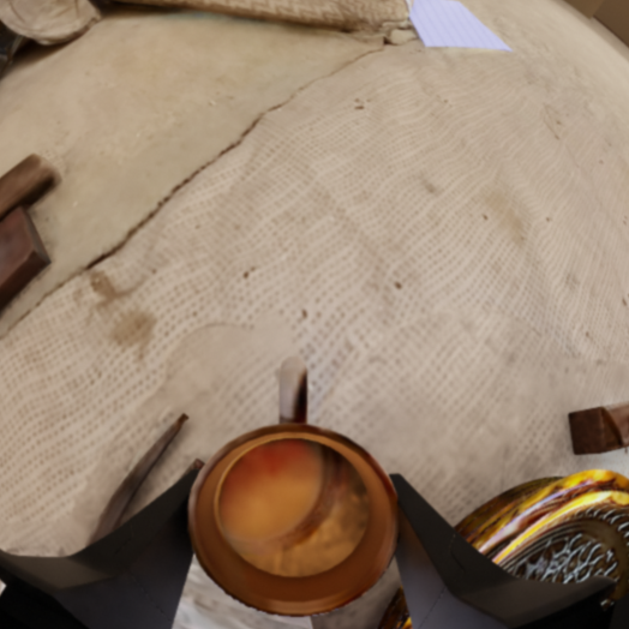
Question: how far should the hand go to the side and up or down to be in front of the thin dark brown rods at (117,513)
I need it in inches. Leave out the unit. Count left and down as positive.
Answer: (+4.0, +2.4)

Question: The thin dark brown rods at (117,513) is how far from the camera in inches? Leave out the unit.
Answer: 5.4

